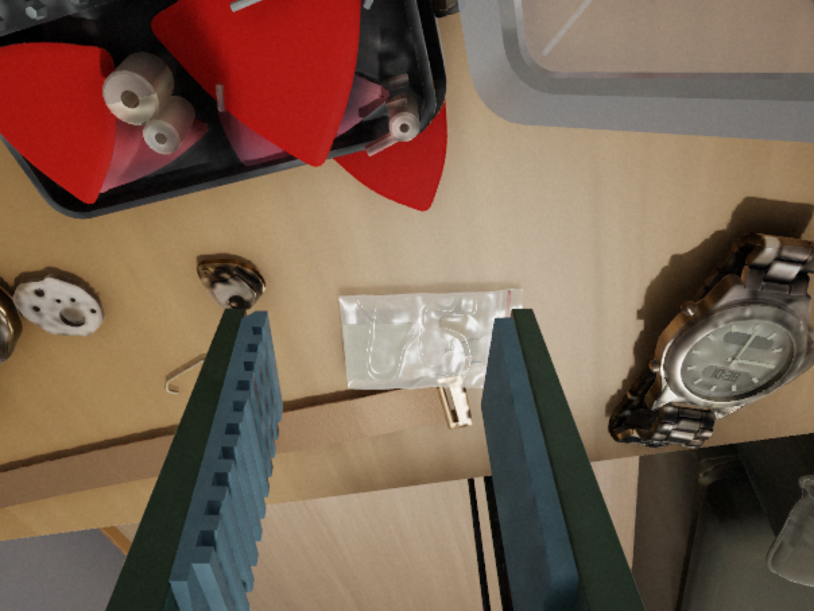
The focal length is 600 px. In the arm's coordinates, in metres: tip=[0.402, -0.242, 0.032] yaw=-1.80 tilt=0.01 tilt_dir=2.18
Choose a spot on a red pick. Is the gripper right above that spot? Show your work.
Red pick: pixel (38, 80)
Spot straight below the gripper: (381, 168)
Offset right in the image ~ -0.063 m
Offset up in the image ~ 0.038 m
Image right, in the arm's axes = (cos(yaw), sin(yaw)) = (cos(-1.80), sin(-1.80)) = (-0.227, -0.974)
Image up, in the arm's axes = (-sin(yaw), cos(yaw)) = (0.974, -0.227)
Move = offset right * image right + offset up * image up = -0.063 * (-0.227, -0.974) + 0.038 * (0.974, -0.227) = (0.051, 0.053) m
Target = tip + move = (0.402, -0.242) + (0.051, 0.053) = (0.453, -0.189) m
Length of the move = sqrt(0.051**2 + 0.053**2) = 0.074 m
Lined up (within 0.02 m)? 0.074 >= 0.02, so no
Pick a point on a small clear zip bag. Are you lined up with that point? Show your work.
Small clear zip bag: pixel (390, 351)
Spot straight below the gripper: (381, 168)
Offset right in the image ~ 0.003 m
Offset up in the image ~ -0.064 m
Image right, in the arm's axes = (cos(yaw), sin(yaw)) = (cos(-1.80), sin(-1.80)) = (-0.227, -0.974)
Image up, in the arm's axes = (-sin(yaw), cos(yaw)) = (0.974, -0.227)
Move = offset right * image right + offset up * image up = 0.003 * (-0.227, -0.974) + (-0.064) * (0.974, -0.227) = (-0.063, 0.012) m
Target = tip + move = (0.402, -0.242) + (-0.063, 0.012) = (0.339, -0.230) m
Length of the move = sqrt((-0.063)**2 + 0.012**2) = 0.064 m
Lined up (within 0.02 m)? 0.064 >= 0.02, so no
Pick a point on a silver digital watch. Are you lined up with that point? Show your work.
Silver digital watch: pixel (696, 360)
Spot straight below the gripper: (381, 168)
Offset right in the image ~ 0.098 m
Offset up in the image ~ -0.055 m
Image right, in the arm's axes = (cos(yaw), sin(yaw)) = (cos(-1.80), sin(-1.80)) = (-0.227, -0.974)
Image up, in the arm's axes = (-sin(yaw), cos(yaw)) = (0.974, -0.227)
Move = offset right * image right + offset up * image up = 0.098 * (-0.227, -0.974) + (-0.055) * (0.974, -0.227) = (-0.076, -0.083) m
Target = tip + move = (0.402, -0.242) + (-0.076, -0.083) = (0.326, -0.325) m
Length of the move = sqrt((-0.076)**2 + (-0.083)**2) = 0.113 m
Lined up (within 0.02 m)? 0.113 >= 0.02, so no
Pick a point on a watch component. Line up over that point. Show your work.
Watch component: pixel (465, 421)
Spot straight below the gripper: (381, 168)
Offset right in the image ~ 0.032 m
Offset up in the image ~ -0.105 m
Image right, in the arm's axes = (cos(yaw), sin(yaw)) = (cos(-1.80), sin(-1.80)) = (-0.227, -0.974)
Image up, in the arm's axes = (-sin(yaw), cos(yaw)) = (0.974, -0.227)
Move = offset right * image right + offset up * image up = 0.032 * (-0.227, -0.974) + (-0.105) * (0.974, -0.227) = (-0.110, -0.007) m
Target = tip + move = (0.402, -0.242) + (-0.110, -0.007) = (0.292, -0.249) m
Length of the move = sqrt((-0.110)**2 + (-0.007)**2) = 0.110 m
Lined up to begin with (within 0.02 m)? 0.110 >= 0.02, so no
